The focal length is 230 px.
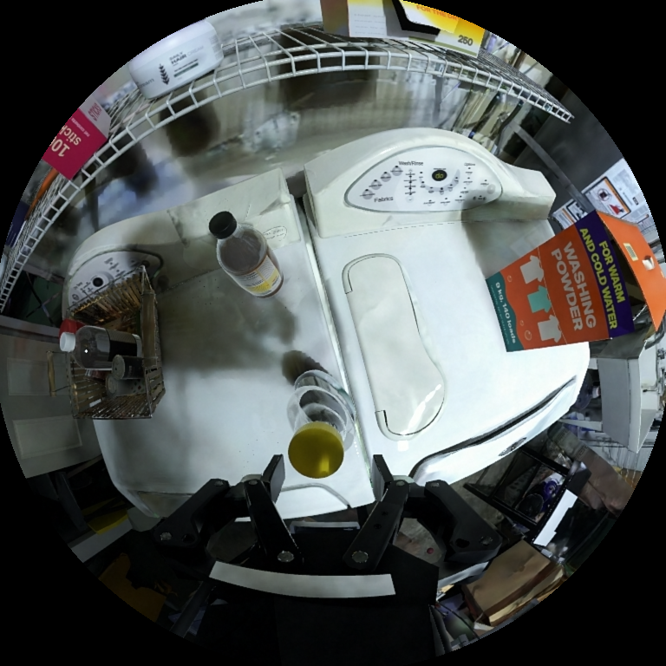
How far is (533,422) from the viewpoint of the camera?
0.36m

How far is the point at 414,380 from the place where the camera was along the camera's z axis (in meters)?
0.35

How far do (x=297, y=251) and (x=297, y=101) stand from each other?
40.5 centimetres

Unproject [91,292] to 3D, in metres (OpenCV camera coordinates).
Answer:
(-0.528, -0.088, 0.311)

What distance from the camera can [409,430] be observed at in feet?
1.13

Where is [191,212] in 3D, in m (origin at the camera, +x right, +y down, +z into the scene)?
(-0.262, -0.223, 0.337)

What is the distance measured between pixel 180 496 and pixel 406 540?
60.40 inches

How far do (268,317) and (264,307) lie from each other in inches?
0.77

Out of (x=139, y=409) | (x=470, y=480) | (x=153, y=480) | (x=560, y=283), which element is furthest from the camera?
(x=470, y=480)

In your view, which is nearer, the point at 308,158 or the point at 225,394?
the point at 225,394

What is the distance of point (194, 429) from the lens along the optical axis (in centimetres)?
36.2

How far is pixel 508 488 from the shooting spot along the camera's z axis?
1108 mm

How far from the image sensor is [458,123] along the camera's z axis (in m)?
0.48

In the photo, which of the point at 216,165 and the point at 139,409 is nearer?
the point at 139,409

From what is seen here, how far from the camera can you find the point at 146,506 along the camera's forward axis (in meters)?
0.37

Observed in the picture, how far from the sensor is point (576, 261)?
17.3cm

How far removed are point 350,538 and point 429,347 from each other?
13.44 inches
